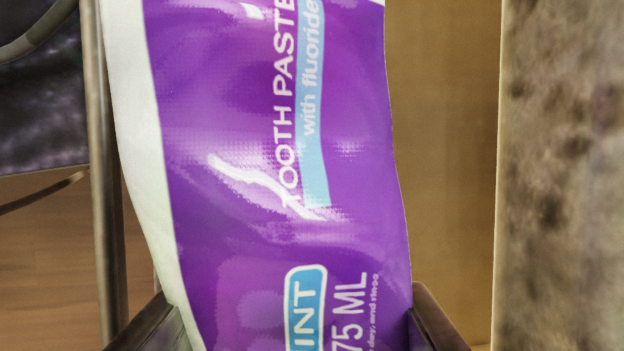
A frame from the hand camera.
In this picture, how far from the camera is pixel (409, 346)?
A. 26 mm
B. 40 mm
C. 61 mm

C

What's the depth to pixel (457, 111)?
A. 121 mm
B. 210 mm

B

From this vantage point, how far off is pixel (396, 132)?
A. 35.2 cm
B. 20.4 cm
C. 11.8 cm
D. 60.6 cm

B

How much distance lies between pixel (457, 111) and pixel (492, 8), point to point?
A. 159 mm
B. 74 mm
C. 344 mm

B

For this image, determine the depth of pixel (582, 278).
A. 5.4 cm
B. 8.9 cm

A

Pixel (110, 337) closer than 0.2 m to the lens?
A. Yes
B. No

A

